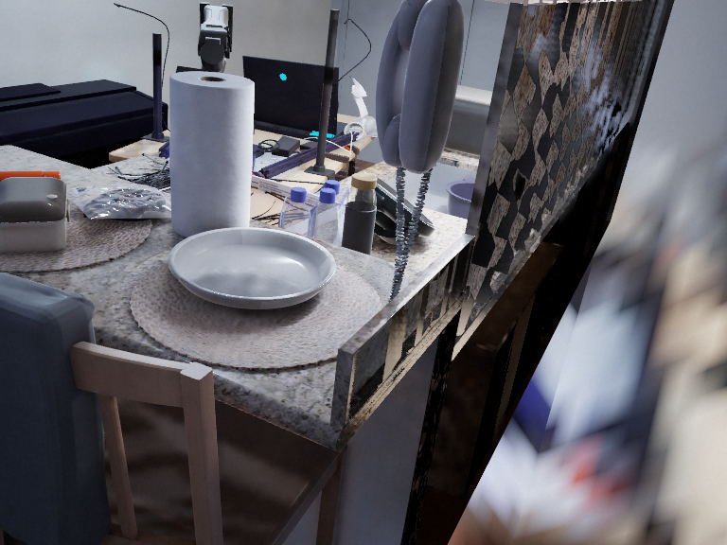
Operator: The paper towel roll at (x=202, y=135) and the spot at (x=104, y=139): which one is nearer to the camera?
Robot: The paper towel roll at (x=202, y=135).
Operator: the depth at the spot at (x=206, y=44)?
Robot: About 5.2 ft.
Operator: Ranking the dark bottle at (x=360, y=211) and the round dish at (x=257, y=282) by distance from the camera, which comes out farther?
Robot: The dark bottle.
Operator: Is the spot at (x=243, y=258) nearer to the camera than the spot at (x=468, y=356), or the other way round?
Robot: The spot at (x=243, y=258).
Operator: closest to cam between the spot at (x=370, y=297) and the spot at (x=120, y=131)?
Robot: The spot at (x=370, y=297).
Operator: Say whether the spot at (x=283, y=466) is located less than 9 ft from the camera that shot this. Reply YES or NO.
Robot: YES.
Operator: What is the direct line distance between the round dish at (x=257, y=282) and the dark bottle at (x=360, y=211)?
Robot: About 1.1 ft.
